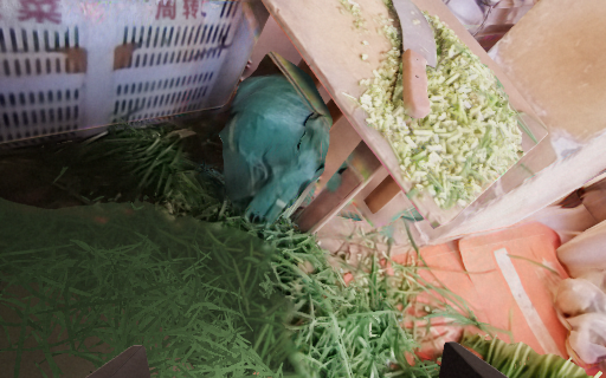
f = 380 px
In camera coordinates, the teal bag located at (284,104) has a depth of 22 inches.
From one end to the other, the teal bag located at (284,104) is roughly 10 inches.
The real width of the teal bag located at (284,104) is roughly 7 inches.
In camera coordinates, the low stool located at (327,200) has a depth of 25 inches.
